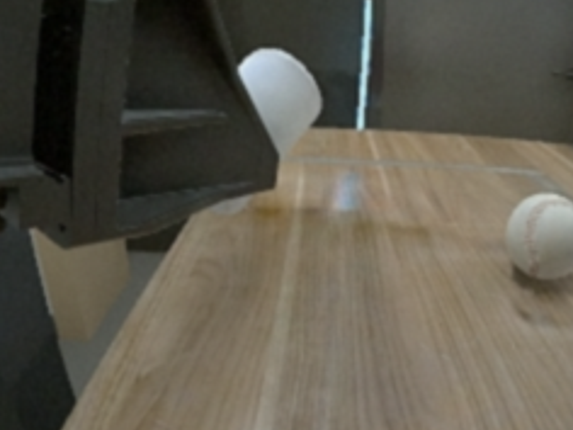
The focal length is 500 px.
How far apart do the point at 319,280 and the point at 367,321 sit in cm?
6.7

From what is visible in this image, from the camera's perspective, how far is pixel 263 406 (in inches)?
10.45

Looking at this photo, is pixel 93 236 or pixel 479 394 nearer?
pixel 93 236

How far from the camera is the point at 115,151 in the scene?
0.298 ft

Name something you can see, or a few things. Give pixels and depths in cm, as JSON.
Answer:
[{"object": "white ball", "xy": [532, 229], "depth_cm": 36.6}]

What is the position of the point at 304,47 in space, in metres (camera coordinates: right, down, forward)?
(0.075, -0.677, 1.938)

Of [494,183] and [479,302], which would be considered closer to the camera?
[479,302]

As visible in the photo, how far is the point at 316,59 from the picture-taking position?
76.93 inches

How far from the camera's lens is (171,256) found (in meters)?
0.438

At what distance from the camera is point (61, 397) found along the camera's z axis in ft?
2.133

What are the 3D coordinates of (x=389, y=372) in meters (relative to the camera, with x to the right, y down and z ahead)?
(0.064, 0.097, 0.292)

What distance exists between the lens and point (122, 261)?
2.044 metres

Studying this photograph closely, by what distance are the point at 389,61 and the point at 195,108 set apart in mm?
1979

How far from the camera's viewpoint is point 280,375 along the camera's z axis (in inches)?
11.47

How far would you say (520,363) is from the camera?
0.294 m

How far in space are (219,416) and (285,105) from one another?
179 mm

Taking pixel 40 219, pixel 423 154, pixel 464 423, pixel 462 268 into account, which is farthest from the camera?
pixel 423 154

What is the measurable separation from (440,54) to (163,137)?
2.032 m
